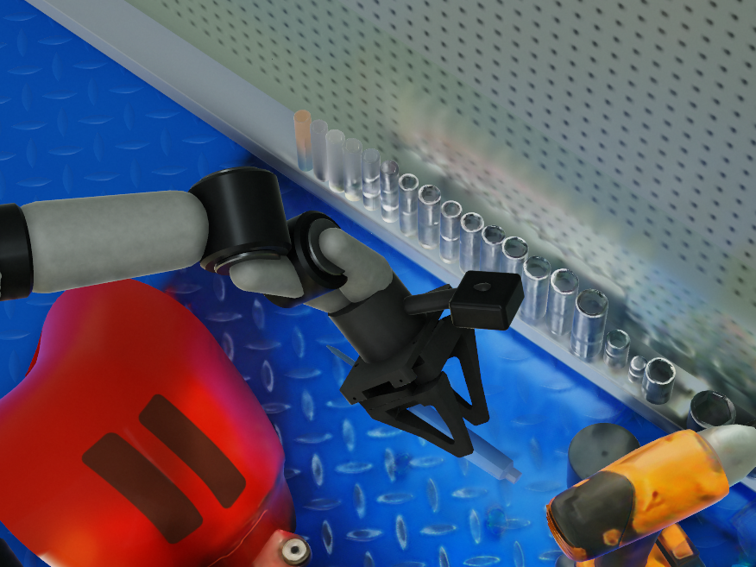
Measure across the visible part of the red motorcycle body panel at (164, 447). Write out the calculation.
Physical span ≈ 23.2 cm
Opposite edges: (40, 558), (243, 377)
Span in pixels = √((243 - 40)² + (558 - 377)²) = 272 px
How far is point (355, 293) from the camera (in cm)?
155.1
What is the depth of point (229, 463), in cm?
171.2
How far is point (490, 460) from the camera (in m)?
1.841
